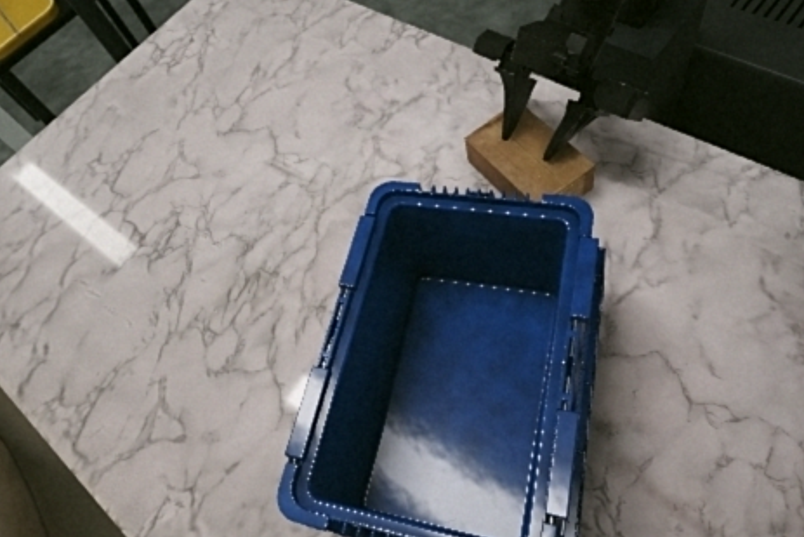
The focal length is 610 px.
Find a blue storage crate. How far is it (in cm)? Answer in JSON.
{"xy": [402, 398], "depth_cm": 60.4}
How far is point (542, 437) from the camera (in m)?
0.436
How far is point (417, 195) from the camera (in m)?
0.555
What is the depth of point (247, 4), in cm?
97.4
